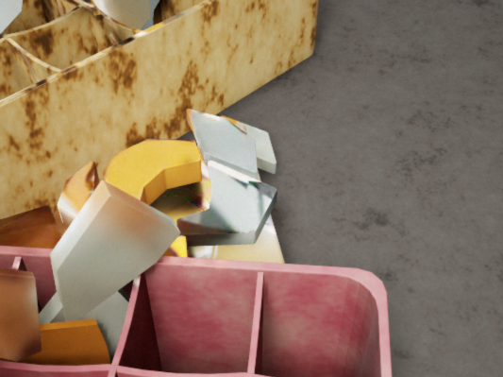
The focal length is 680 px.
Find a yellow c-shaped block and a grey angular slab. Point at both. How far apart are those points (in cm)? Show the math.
Yellow c-shaped block: at (127, 173), depth ≈ 48.9 cm
Grey angular slab: at (243, 221), depth ≈ 47.5 cm
Gap in the image plane ≈ 9.0 cm
Depth gap = 48.9 − 47.5 = 1.4 cm
Total distance = √(gap in the image plane² + depth gap²) = √(9.0² + 1.4²) = 9.1 cm
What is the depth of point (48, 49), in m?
0.552
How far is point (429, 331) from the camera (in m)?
0.495
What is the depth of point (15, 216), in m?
0.475
